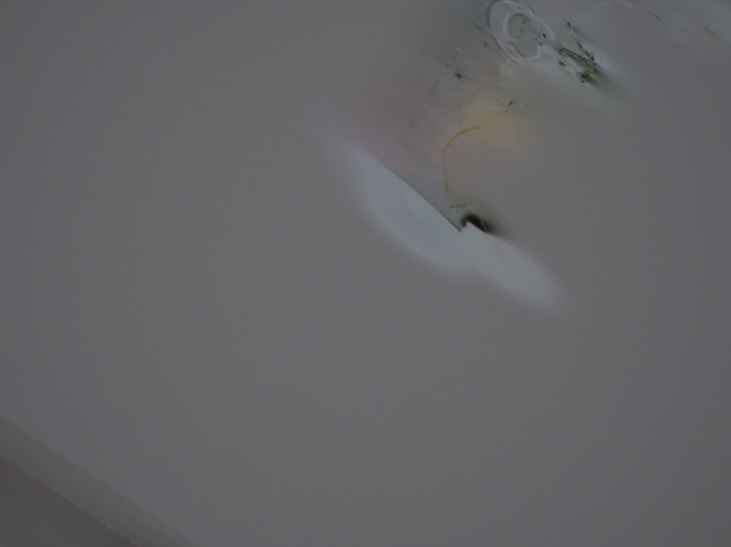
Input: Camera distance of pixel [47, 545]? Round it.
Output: Roughly 1.4 m
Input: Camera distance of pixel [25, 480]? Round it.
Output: Roughly 1.4 m
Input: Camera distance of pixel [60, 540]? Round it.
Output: Roughly 1.4 m
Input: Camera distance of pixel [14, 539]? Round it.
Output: Roughly 1.3 m
